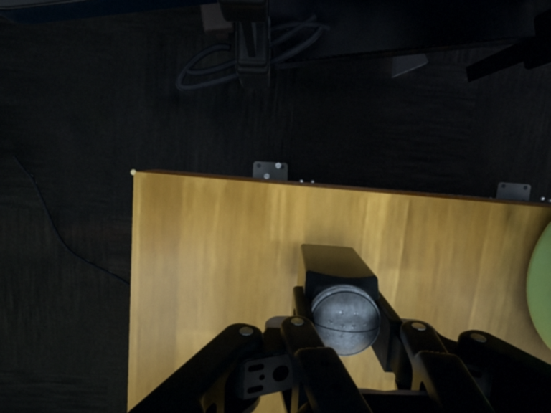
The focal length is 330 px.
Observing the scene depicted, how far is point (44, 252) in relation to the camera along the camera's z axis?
953mm

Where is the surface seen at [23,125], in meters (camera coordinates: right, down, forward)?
(-0.693, -0.222, 0.902)

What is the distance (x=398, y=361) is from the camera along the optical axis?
0.122m

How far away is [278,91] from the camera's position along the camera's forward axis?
0.900 metres

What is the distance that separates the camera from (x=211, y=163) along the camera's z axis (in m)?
0.925

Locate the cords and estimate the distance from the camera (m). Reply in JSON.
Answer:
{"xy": [216, 82], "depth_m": 0.265}

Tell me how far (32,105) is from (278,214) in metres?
0.991

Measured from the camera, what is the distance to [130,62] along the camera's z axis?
34.75 inches

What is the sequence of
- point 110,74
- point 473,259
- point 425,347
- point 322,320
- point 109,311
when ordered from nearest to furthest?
1. point 425,347
2. point 322,320
3. point 473,259
4. point 110,74
5. point 109,311

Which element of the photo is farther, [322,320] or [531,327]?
[531,327]

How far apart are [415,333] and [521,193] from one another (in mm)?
1056

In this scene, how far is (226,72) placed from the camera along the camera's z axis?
2.921 ft

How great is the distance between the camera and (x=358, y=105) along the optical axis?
35.78 inches

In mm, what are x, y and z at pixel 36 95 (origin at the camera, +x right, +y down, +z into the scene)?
(-649, -303, 891)

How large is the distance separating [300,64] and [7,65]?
97.5 cm

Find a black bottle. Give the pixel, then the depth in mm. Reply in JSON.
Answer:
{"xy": [328, 292], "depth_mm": 138}

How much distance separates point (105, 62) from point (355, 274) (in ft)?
3.200

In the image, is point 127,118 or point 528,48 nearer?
point 528,48

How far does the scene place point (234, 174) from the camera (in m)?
0.930
